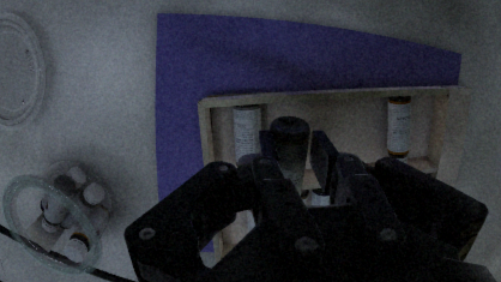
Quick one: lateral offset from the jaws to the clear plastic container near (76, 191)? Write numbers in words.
Left one hundred eighty-five millimetres.

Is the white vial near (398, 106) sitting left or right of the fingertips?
Right.

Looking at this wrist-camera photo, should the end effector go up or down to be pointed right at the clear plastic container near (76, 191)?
Down.

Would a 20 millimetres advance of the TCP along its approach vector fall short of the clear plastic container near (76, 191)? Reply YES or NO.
YES.

